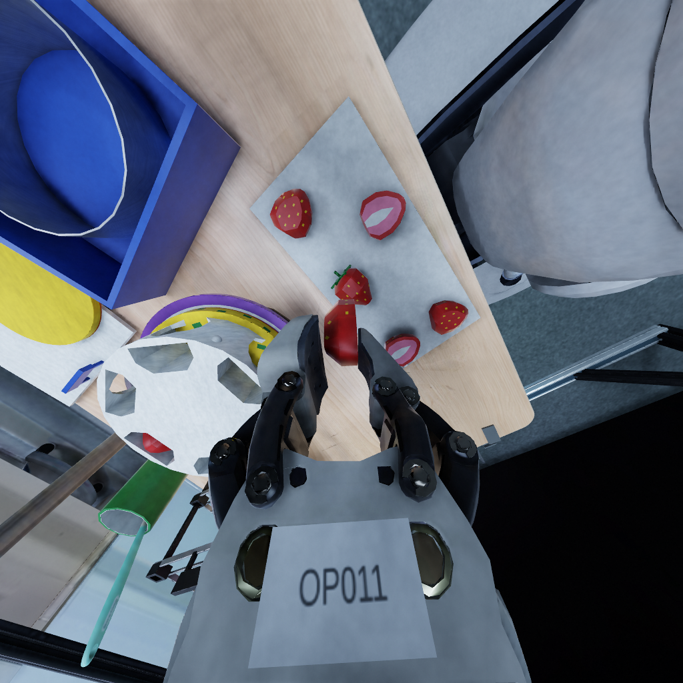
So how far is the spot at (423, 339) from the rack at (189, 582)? About 0.356m.
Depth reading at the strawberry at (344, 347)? That's 0.114m.
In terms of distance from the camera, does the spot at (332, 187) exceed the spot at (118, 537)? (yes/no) no
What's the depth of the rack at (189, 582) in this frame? It's roughly 0.205m from the lens.
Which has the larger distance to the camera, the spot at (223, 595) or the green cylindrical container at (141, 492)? The green cylindrical container at (141, 492) is deeper.
